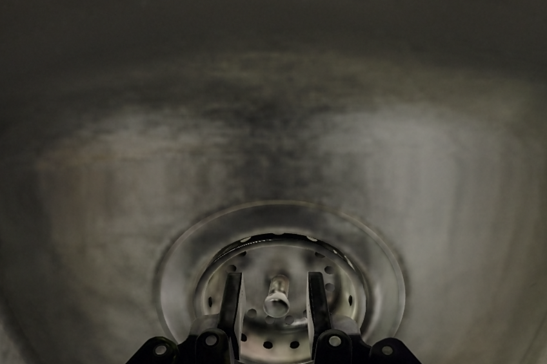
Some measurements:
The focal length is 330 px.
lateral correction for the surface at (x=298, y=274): right
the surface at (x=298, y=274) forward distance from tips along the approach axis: 15 mm
